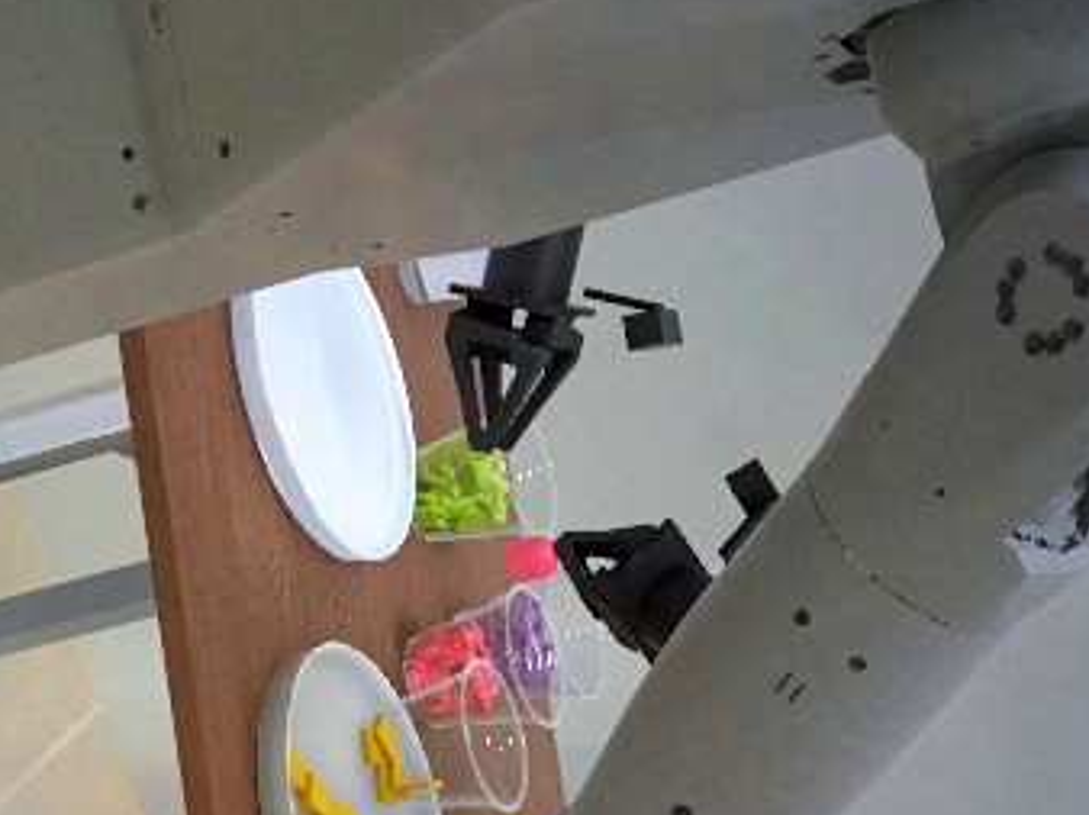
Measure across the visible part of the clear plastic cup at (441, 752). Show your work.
Actual span: about 7.8 cm
Edges: (441, 683), (441, 807)
Span in pixels = 807 - 683 = 124 px
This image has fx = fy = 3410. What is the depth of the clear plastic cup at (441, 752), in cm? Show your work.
Depth = focal length * actual span / span in pixels = 3410 * 7.8 / 124 = 214.5 cm
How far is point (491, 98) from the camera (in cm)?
136.5
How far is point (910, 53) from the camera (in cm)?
136.5
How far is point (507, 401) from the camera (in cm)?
216.0
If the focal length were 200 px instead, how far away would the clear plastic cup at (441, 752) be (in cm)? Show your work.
Depth = focal length * actual span / span in pixels = 200 * 7.8 / 124 = 12.6 cm
